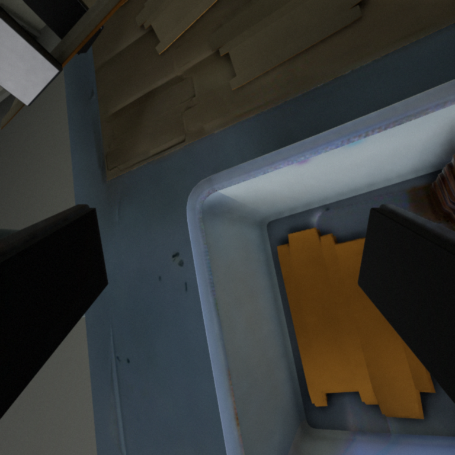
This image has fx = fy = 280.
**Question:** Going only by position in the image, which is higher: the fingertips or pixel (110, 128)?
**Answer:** Pixel (110, 128).

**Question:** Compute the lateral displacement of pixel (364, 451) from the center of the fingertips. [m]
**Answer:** Right 0.094 metres.

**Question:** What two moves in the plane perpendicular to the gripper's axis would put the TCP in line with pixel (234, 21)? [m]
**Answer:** Right 0.001 metres, up 0.143 metres.

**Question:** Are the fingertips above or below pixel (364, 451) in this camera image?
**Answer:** Above.

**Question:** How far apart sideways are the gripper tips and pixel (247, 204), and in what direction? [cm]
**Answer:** Right 1.2 centimetres.

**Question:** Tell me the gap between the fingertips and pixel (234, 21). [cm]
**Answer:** 29.1 centimetres.

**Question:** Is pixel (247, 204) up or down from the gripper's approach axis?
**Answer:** Down.

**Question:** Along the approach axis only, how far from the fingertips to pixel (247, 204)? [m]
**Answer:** 0.125 metres.

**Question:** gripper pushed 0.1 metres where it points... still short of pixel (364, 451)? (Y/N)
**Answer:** N.

